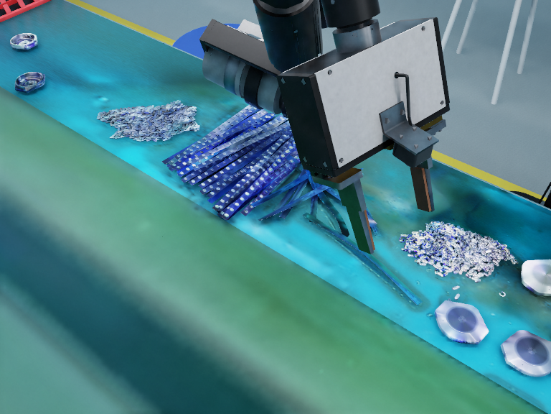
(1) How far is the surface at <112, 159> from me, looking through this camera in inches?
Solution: Close to 31.2 inches.
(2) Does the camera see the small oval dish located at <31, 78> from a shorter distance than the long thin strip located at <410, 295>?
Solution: No
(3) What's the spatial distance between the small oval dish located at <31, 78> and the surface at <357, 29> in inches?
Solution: Best guess: 28.5 inches.
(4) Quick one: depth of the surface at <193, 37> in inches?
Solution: 64.6 inches, roughly.
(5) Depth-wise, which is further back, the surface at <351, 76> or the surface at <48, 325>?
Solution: the surface at <48, 325>
